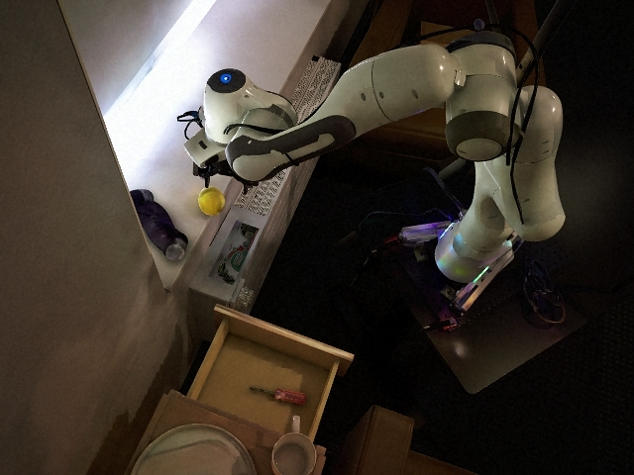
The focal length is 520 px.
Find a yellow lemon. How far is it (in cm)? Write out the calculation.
Pixel: (211, 201)
Endpoints: (211, 187), (211, 215)
Size in pixels = 215 - 187 = 28 px
Physical size ≈ 7.4 cm
Distance from the camera = focal length * physical size / size in pixels = 520 * 7.4 / 28 = 137.4 cm
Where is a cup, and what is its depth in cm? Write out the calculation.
Pixel: (287, 456)
Endpoints: (274, 445), (314, 445)
Size in pixels = 314 - 274 = 40 px
Physical size ≈ 8.2 cm
Distance from the camera = focal length * physical size / size in pixels = 520 * 8.2 / 40 = 106.6 cm
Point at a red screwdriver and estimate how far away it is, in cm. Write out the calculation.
Pixel: (280, 395)
Endpoints: (249, 388), (305, 399)
Size in pixels = sqrt((305 - 249)^2 + (399 - 388)^2) = 57 px
Physical size ≈ 14.9 cm
Distance from the camera = focal length * physical size / size in pixels = 520 * 14.9 / 57 = 135.9 cm
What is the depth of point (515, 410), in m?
2.023
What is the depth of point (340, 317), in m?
2.125
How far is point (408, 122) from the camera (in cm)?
211.9
